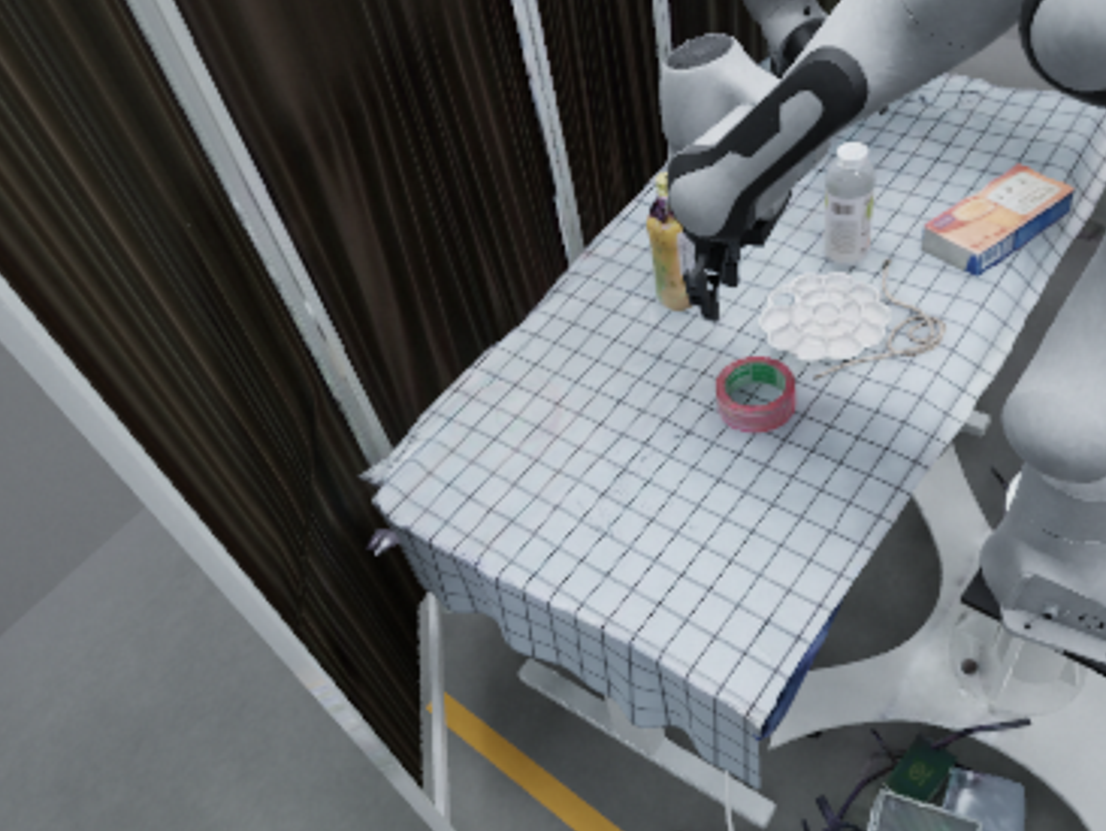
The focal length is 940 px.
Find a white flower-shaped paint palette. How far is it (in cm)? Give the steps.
Position in the image: (826, 318)
Edge pixels: (759, 317), (891, 317)
Size in the image = 891 − 759 = 132 px
Actual size ≈ 18.2 cm
Distance from the camera = focal length × actual size / size in the image = 940 × 18.2 / 132 = 129.6 cm
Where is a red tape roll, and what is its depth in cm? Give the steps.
Position in the image: (750, 421)
Edge pixels: (716, 394), (794, 394)
Size in the image = 794 − 716 = 78 px
Actual size ≈ 9.9 cm
Distance from the camera = focal length × actual size / size in the image = 940 × 9.9 / 78 = 119.3 cm
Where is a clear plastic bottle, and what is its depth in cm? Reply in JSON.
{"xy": [844, 182], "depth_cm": 129.6}
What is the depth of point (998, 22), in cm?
65.7
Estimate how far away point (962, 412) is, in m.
1.219
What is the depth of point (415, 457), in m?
1.319
